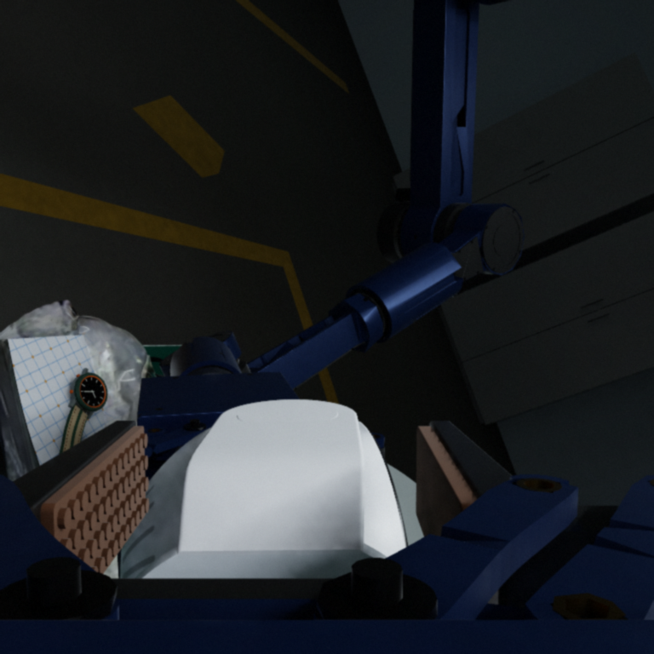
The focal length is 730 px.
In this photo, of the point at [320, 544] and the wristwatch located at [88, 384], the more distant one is the wristwatch located at [88, 384].
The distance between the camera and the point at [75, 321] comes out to 29.2 in.
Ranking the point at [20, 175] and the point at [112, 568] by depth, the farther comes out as the point at [20, 175].
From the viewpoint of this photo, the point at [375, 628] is 2.0 in away.
